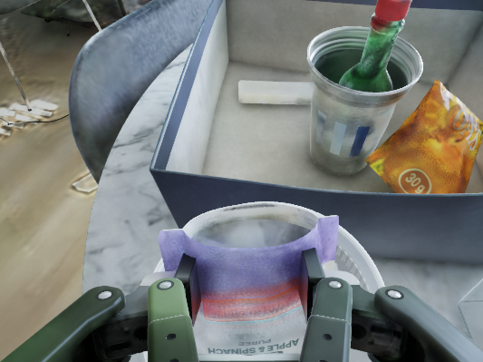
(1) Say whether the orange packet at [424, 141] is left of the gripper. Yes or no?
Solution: No
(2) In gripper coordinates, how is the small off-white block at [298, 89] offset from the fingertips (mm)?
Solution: Right by 57 mm, up by 57 mm, forward by 306 mm
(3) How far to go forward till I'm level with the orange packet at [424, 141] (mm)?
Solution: ~146 mm
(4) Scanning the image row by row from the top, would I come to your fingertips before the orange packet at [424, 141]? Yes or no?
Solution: No
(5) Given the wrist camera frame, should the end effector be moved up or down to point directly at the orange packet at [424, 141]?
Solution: Up
